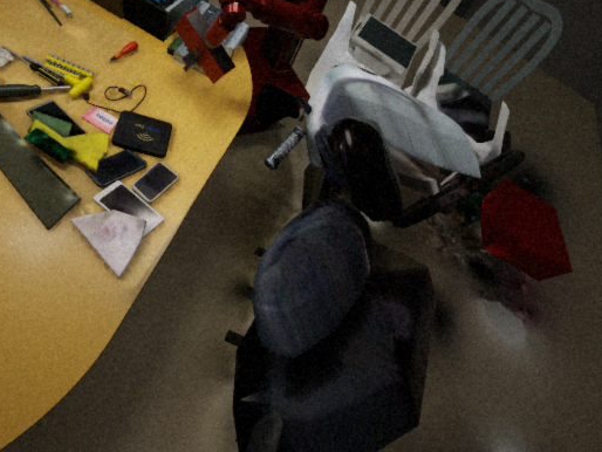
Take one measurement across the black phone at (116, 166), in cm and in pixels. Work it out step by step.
True size ≈ 11.9 cm
Edge pixels: (91, 179), (139, 156)
Apparent size = √((139 − 91)² + (179 − 156)²) = 53 px
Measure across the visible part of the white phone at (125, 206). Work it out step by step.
True size ≈ 14.1 cm
Edge pixels: (104, 188), (153, 229)
Apparent size = √((153 − 104)² + (229 − 188)²) = 64 px
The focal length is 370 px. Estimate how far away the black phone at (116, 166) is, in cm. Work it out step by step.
Depth = focal length × true size ÷ apparent size = 370 × 11.9 ÷ 53 = 83.1 cm
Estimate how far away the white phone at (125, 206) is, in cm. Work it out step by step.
Depth = focal length × true size ÷ apparent size = 370 × 14.1 ÷ 64 = 81.5 cm
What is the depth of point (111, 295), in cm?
72.7
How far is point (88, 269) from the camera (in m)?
0.734
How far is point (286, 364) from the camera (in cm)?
100.5
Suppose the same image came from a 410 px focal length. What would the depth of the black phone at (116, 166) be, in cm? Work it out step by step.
Depth = focal length × true size ÷ apparent size = 410 × 11.9 ÷ 53 = 92.1 cm
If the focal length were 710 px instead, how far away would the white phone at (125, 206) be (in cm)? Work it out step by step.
Depth = focal length × true size ÷ apparent size = 710 × 14.1 ÷ 64 = 156.4 cm
